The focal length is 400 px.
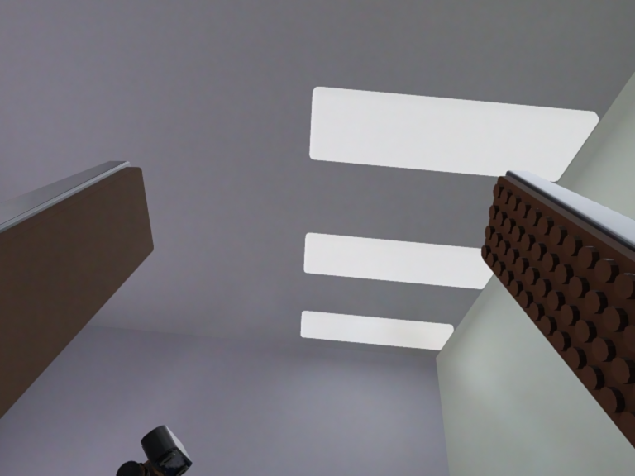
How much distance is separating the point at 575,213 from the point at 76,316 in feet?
0.268

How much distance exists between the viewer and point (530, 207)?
7.3cm

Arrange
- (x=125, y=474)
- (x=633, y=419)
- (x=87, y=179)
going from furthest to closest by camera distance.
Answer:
(x=125, y=474) → (x=87, y=179) → (x=633, y=419)

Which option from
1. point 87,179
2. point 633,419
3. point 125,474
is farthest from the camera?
point 125,474

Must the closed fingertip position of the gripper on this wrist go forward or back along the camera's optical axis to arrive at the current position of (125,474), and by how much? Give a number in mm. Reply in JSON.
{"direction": "forward", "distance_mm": 527}

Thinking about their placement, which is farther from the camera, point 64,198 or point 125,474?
point 125,474

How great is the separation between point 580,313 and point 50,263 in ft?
0.255

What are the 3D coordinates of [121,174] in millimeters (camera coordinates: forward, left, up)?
(81, 39, 13)

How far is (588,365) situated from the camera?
5.5 cm

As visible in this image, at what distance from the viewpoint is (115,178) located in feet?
0.255

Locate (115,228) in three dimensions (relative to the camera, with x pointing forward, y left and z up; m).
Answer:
(0.077, 0.039, 0.002)

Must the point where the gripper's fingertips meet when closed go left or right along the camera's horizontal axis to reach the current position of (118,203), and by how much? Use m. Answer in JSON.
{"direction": "left", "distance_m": 0.038}

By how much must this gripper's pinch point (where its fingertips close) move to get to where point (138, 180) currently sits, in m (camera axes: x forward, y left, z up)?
(-0.017, 0.038, 0.002)

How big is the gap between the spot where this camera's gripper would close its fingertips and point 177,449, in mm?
681

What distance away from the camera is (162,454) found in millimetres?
620

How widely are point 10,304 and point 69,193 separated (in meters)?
0.023

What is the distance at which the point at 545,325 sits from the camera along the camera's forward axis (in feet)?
0.216

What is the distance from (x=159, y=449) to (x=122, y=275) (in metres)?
0.659

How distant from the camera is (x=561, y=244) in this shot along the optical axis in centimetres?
6.3

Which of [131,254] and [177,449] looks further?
[177,449]

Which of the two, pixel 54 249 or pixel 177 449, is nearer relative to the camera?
pixel 54 249

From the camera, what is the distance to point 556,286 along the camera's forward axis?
0.065 m

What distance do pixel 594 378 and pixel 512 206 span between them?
3.5cm

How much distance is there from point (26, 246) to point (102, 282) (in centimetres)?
2.0

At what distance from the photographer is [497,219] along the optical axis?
8.5 cm

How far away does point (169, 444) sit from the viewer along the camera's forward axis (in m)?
0.629

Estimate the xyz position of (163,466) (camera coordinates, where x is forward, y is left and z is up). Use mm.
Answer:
(649, 248, -368)
